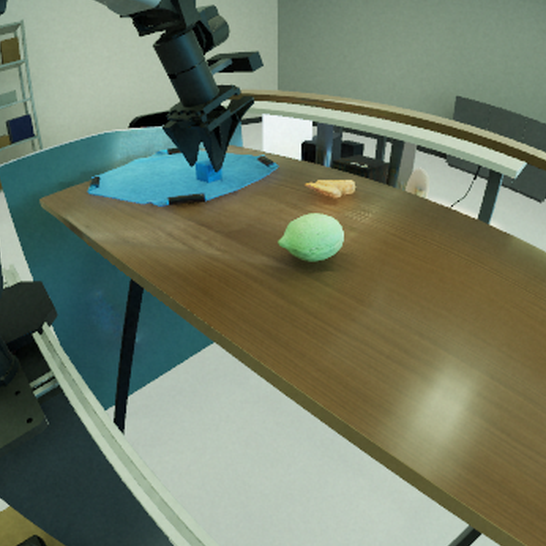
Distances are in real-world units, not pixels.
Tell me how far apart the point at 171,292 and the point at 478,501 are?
265 mm

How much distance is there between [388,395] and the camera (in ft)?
0.667

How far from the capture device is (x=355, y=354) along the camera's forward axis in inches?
9.18

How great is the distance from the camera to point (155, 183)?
1.731ft

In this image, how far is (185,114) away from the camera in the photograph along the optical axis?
45.8 centimetres

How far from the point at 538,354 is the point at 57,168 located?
0.803 metres

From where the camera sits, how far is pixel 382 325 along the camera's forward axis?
26.0 cm

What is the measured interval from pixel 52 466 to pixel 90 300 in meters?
0.565

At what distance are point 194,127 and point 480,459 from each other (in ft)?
1.551

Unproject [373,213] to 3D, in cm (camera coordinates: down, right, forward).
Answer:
(-7.8, 12.9, 44.7)

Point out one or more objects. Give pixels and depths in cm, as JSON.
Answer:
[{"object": "blue cloth", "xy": [147, 175], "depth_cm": 56.8}, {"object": "green lime", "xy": [325, 237], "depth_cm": 30.8}]

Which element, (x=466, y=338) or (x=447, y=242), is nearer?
(x=466, y=338)

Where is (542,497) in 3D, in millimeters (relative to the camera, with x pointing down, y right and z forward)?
(120, 161, 135)

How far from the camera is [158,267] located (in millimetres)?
319

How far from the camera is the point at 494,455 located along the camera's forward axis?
0.163 meters

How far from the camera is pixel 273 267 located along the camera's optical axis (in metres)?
0.323

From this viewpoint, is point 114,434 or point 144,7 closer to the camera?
point 114,434

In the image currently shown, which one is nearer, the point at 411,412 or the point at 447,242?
the point at 411,412
